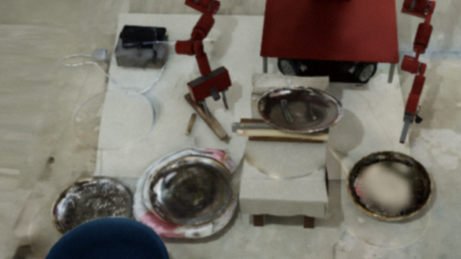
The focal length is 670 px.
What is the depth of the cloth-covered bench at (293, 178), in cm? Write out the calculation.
Actual span ≈ 34.8 cm
Opposite edges: (230, 179), (328, 178)
Apparent span = √((328 − 230)² + (179 − 178)²) = 98 px
Distance from the camera = focal length × actual span / apparent span = 670 × 34.8 / 98 = 237.9 cm
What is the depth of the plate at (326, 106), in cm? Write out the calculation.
Actual span ≈ 32.3 cm
Opposite edges: (256, 109), (344, 109)
Apparent span = 344 − 256 = 88 px
Distance from the camera = focal length × actual span / apparent span = 670 × 32.3 / 88 = 245.9 cm
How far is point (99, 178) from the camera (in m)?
2.620
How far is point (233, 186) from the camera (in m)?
2.382
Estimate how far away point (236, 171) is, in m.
2.408
